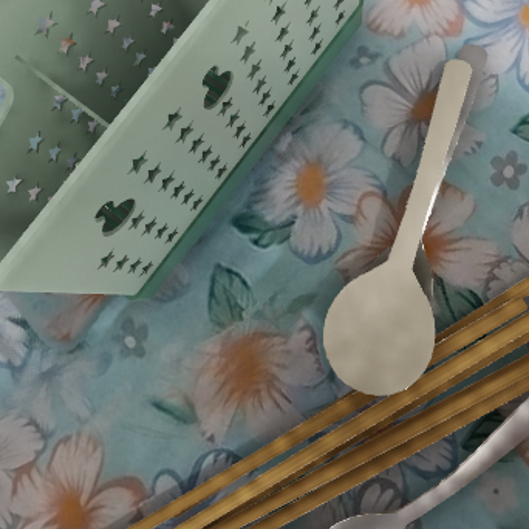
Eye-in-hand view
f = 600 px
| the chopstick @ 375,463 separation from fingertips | 24.4 cm |
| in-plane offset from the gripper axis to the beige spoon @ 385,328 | right: 5.8 cm; down: 9.0 cm |
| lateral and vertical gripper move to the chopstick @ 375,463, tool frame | right: 5.2 cm; down: 15.1 cm |
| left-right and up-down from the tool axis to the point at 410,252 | right: 6.9 cm; down: 5.4 cm |
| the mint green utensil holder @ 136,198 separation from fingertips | 16.5 cm |
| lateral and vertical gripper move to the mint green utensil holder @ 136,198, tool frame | left: 4.7 cm; down: 1.6 cm |
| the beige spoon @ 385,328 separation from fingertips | 22.8 cm |
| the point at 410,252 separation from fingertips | 22.3 cm |
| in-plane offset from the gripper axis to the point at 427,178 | right: 7.8 cm; down: 2.0 cm |
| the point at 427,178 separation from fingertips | 22.7 cm |
